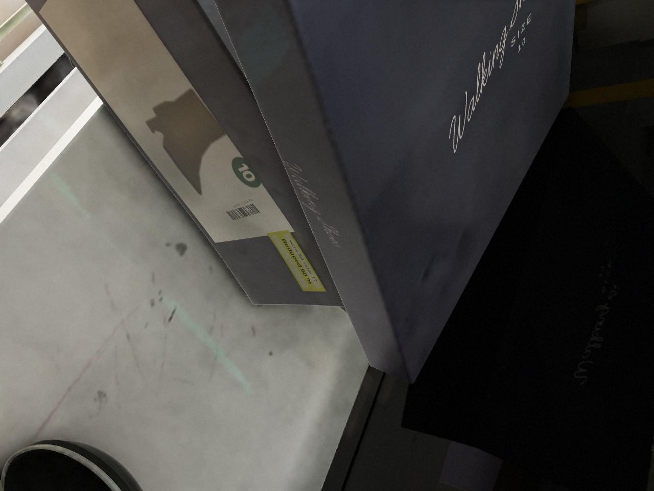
how far is it the surface at (159, 296) to the surface at (43, 472)
Reply in plain English.
=> They're about 4.2 inches apart.
how far is it the surface at (283, 400) to the surface at (622, 341)
Reply in plain English.
=> They're about 9.2 inches apart.
how far is it the surface at (131, 126) to the surface at (115, 30)
Reply in plain English.
=> They're about 2.3 inches apart.
Of the two, the surface at (131, 126) and the surface at (115, 30), which is closest to the camera? Reply in plain English.
=> The surface at (115, 30), by the look of it.
Determine whether the surface at (283, 400) is located at a distance greater than 9 inches from the camera. True or false?
=> true
